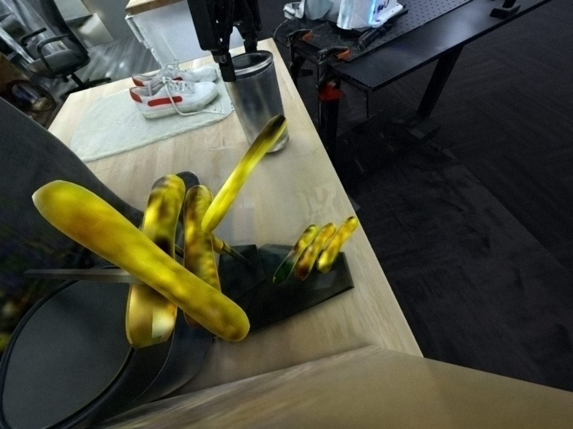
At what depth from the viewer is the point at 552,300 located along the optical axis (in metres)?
0.948

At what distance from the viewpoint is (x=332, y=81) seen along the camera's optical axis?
717mm

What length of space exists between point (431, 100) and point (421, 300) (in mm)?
1201

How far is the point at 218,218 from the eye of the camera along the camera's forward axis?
0.137 m

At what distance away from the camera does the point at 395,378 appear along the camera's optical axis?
0.094 m

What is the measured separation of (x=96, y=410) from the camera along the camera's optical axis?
0.158 meters

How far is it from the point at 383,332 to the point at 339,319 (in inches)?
2.28

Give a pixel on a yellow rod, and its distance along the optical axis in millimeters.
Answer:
(143, 266), 104 millimeters

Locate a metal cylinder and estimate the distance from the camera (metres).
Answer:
(254, 60), 0.335 metres

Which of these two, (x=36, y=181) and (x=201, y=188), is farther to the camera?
(x=36, y=181)

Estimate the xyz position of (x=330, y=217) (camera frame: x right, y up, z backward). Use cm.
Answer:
(7.9, -0.6, -36.6)

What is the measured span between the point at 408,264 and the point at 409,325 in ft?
0.988

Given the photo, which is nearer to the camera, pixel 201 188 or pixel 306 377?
pixel 306 377

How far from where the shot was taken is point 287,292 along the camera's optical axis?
0.281m

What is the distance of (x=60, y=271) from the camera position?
0.168m

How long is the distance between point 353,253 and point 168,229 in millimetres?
268

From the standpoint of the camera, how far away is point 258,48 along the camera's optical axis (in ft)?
2.495

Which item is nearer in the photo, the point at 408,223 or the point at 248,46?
the point at 248,46

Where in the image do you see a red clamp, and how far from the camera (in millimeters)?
(330,94), 753 millimeters

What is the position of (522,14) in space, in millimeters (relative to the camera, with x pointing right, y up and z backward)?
(772, 655, -674)
